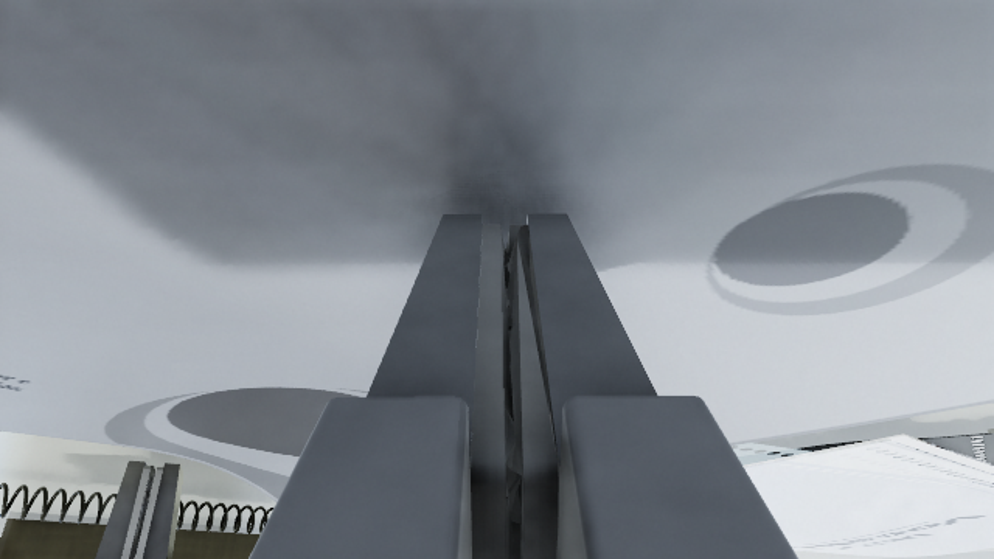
In the gripper frame, the vertical correction needed to align with the black spiral binding coil at pixel (x=5, y=508) is 13.8 cm down.
Along the tool axis, the black spiral binding coil at pixel (x=5, y=508) sits beyond the tool tip by 9.9 cm.
The side offset from the fingertips to the black spiral binding coil at pixel (x=5, y=508) works out to 17.3 cm to the left.
